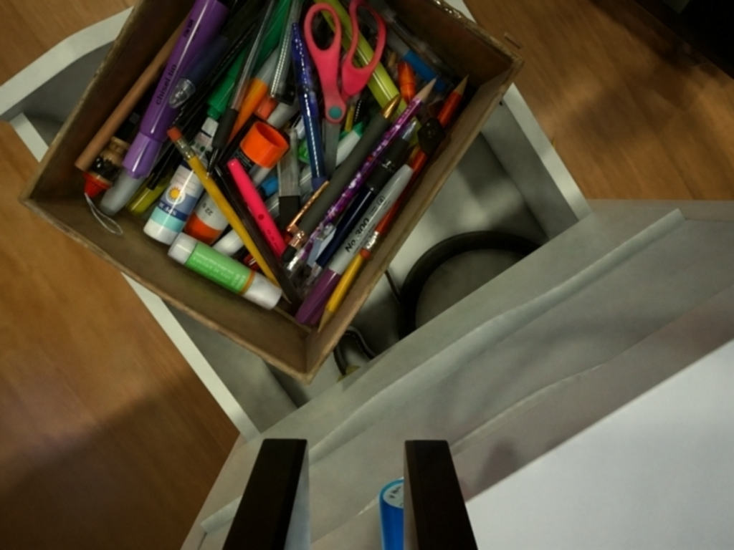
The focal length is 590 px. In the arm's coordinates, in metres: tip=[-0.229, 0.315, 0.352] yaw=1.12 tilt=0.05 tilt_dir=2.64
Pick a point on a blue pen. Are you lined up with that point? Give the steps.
Blue pen: at (303, 64)
Going straight down, the gripper lands at: (363, 263)
Offset right in the image: about -0.038 m
Offset up in the image: about 0.132 m
Image right, in the arm's axes = (cos(yaw), sin(yaw)) = (cos(1.12), sin(1.12)) = (0.436, 0.900)
Image up, in the arm's axes = (-sin(yaw), cos(yaw)) = (-0.900, 0.436)
Move = offset right * image right + offset up * image up = -0.038 * (0.436, 0.900) + 0.132 * (-0.900, 0.436) = (-0.135, 0.023) m
Target = tip + move = (-0.229, 0.315) + (-0.135, 0.023) = (-0.364, 0.338) m
Length of the move = sqrt((-0.135)^2 + 0.023^2) = 0.137 m
Lined up (within 0.02 m)? 0.137 >= 0.02, so no
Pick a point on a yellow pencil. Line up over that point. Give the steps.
Yellow pencil: at (178, 137)
Going straight down, the gripper lands at: (363, 263)
Offset right in the image: about -0.113 m
Offset up in the image: about 0.083 m
Image right, in the arm's axes = (cos(yaw), sin(yaw)) = (cos(1.12), sin(1.12)) = (0.436, 0.900)
Image up, in the arm's axes = (-sin(yaw), cos(yaw)) = (-0.900, 0.436)
Move = offset right * image right + offset up * image up = -0.113 * (0.436, 0.900) + 0.083 * (-0.900, 0.436) = (-0.124, -0.066) m
Target = tip + move = (-0.229, 0.315) + (-0.124, -0.066) = (-0.353, 0.249) m
Length of the move = sqrt((-0.124)^2 + (-0.066)^2) = 0.140 m
Lined up already (within 0.02 m)? 0.140 >= 0.02, so no
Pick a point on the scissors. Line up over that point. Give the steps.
Scissors: at (330, 66)
Going straight down, the gripper lands at: (363, 263)
Offset right in the image: about -0.022 m
Offset up in the image: about 0.132 m
Image right, in the arm's axes = (cos(yaw), sin(yaw)) = (cos(1.12), sin(1.12)) = (0.436, 0.900)
Image up, in the arm's axes = (-sin(yaw), cos(yaw)) = (-0.900, 0.436)
Move = offset right * image right + offset up * image up = -0.022 * (0.436, 0.900) + 0.132 * (-0.900, 0.436) = (-0.128, 0.038) m
Target = tip + move = (-0.229, 0.315) + (-0.128, 0.038) = (-0.357, 0.353) m
Length of the move = sqrt((-0.128)^2 + 0.038^2) = 0.134 m
Lined up already (within 0.02 m)? 0.134 >= 0.02, so no
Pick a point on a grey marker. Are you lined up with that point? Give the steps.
Grey marker: at (329, 278)
Going straight down, the gripper lands at: (363, 263)
Offset right in the image: about -0.024 m
Offset up in the image: about -0.008 m
Image right, in the arm's axes = (cos(yaw), sin(yaw)) = (cos(1.12), sin(1.12)) = (0.436, 0.900)
Image up, in the arm's axes = (-sin(yaw), cos(yaw)) = (-0.900, 0.436)
Move = offset right * image right + offset up * image up = -0.024 * (0.436, 0.900) + (-0.008) * (-0.900, 0.436) = (-0.003, -0.025) m
Target = tip + move = (-0.229, 0.315) + (-0.003, -0.025) = (-0.232, 0.290) m
Length of the move = sqrt((-0.003)^2 + (-0.025)^2) = 0.025 m
Lined up (within 0.02 m)? 0.025 >= 0.02, so no
